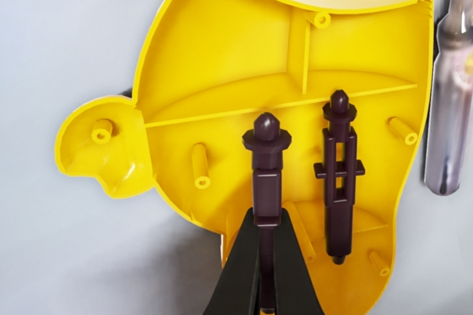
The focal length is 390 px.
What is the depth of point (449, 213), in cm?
19.0
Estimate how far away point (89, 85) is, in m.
0.12
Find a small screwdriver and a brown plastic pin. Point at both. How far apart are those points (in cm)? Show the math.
Small screwdriver: pixel (451, 94), depth ≈ 14.0 cm
Brown plastic pin: pixel (337, 243), depth ≈ 13.2 cm
Gap across the image ≈ 6.5 cm
Depth gap = 14.0 - 13.2 = 0.8 cm
Straight-line distance = √(gap across the image² + depth gap²) = √(6.5² + 0.8²) = 6.5 cm
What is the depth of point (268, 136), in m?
0.09
